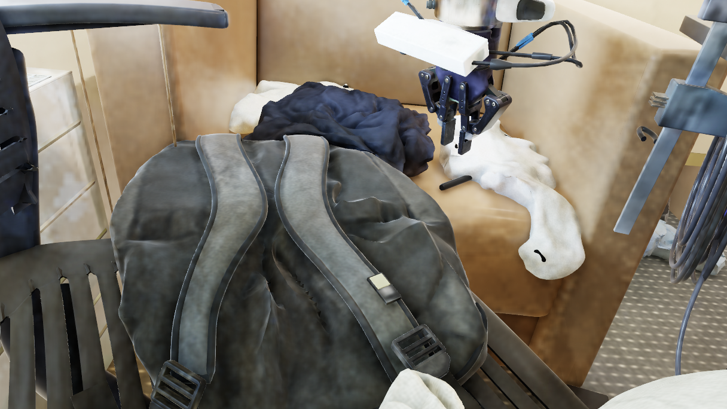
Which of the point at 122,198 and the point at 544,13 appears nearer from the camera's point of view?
the point at 122,198

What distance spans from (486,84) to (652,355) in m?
0.793

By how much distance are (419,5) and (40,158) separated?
771 millimetres

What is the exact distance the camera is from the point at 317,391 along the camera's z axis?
33.5 centimetres

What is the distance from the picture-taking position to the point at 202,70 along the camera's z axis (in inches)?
26.29

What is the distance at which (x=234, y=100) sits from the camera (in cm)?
86.3

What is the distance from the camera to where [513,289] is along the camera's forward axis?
720 millimetres

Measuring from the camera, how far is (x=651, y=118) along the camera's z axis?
0.573 m

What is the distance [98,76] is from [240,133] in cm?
29.7

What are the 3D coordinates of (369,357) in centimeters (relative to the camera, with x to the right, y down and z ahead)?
(0.5, 11.3, 34.6)

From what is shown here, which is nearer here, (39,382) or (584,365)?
(39,382)

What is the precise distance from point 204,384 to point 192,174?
0.969 feet

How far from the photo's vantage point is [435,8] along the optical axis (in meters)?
0.538

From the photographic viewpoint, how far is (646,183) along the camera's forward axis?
46.2 centimetres

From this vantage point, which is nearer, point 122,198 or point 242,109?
point 122,198

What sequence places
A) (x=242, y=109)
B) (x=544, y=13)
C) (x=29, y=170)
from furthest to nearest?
(x=242, y=109)
(x=544, y=13)
(x=29, y=170)

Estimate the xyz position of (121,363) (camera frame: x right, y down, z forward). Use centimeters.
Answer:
(-21.1, 13.9, 40.7)

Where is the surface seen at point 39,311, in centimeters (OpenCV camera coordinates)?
(-34.0, 11.3, 48.8)

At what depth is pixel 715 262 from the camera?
40.0 cm

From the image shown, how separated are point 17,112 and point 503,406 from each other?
0.455 metres

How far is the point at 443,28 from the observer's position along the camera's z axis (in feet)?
1.629

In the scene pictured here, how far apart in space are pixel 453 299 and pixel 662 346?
893 mm

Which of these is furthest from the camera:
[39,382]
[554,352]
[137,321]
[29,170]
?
[554,352]
